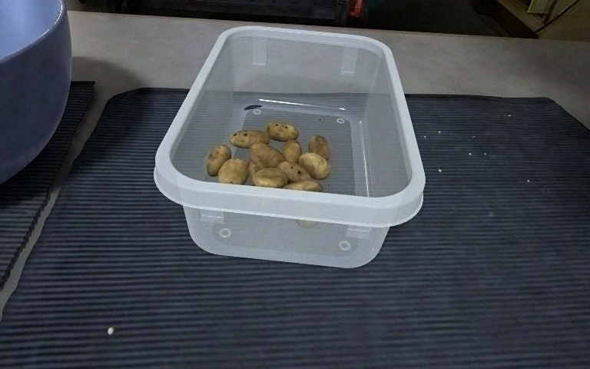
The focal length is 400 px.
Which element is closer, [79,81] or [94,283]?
[94,283]

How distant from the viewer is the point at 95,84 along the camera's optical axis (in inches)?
11.01

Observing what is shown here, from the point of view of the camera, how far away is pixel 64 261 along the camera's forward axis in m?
0.166

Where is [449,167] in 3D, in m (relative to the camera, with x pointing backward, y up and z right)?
(-0.238, 0.010, 0.092)

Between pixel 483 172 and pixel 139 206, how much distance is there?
19.4 centimetres

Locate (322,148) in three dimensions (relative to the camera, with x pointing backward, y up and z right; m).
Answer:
(-0.219, 0.020, 0.015)

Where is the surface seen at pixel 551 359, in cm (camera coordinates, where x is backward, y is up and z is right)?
(-15.2, -6.7, 9.9)

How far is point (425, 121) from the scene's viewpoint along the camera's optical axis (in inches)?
10.77

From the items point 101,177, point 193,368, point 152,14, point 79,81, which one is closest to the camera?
point 193,368

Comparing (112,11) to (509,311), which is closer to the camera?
(509,311)

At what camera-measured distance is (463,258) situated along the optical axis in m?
0.186

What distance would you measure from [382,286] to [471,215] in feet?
0.236

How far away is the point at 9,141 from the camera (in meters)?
0.159

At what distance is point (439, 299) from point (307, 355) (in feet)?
0.205

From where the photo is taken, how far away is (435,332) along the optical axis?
157mm

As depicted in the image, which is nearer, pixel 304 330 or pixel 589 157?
pixel 304 330

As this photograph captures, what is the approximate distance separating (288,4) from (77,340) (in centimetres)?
42.3

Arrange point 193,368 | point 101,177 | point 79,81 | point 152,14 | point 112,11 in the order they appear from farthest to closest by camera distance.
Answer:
point 152,14
point 112,11
point 79,81
point 101,177
point 193,368

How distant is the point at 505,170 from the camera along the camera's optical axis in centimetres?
24.0

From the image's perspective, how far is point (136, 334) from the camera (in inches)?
5.75

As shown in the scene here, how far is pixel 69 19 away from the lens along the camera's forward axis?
1.177 feet

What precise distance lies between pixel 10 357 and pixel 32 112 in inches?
3.66
